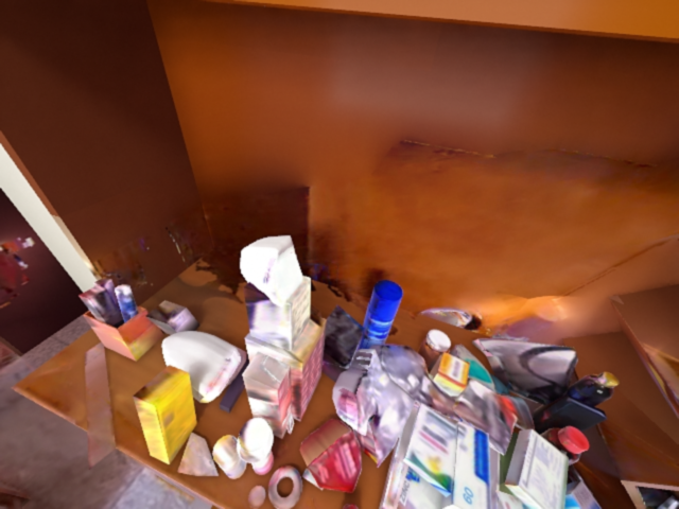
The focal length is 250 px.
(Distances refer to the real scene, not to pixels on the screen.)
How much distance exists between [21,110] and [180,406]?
452 millimetres

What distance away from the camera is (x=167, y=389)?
0.333 m

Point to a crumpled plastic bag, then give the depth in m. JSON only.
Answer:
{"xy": [352, 398], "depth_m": 0.372}

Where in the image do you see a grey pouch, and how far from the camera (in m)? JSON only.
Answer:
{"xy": [551, 381], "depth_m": 0.429}

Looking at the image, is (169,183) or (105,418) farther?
(169,183)

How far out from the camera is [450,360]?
0.449 meters

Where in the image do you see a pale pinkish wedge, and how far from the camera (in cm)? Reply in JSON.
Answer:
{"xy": [203, 460], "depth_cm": 37.3}

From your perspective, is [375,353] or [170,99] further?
[170,99]

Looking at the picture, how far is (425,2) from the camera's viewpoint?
0.466ft

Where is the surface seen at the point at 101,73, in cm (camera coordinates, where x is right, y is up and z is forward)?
(-37.7, 28.7, 40.2)

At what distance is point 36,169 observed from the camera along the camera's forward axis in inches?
14.31

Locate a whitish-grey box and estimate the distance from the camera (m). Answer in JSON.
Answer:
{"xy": [270, 376], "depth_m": 0.318}

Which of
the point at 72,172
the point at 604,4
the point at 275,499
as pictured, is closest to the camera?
the point at 604,4

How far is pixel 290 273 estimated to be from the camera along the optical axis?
0.285 metres

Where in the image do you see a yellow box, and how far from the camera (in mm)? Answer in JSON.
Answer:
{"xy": [171, 414], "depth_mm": 346}

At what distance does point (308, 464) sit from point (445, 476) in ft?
0.603

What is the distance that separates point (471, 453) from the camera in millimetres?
348

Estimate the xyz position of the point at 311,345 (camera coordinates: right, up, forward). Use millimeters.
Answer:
(-37, -121, 338)

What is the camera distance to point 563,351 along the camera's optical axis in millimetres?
415

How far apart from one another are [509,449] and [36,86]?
84.7 centimetres

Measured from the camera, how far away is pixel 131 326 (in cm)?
45.2

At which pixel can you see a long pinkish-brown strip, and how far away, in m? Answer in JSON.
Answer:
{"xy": [103, 429], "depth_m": 0.396}
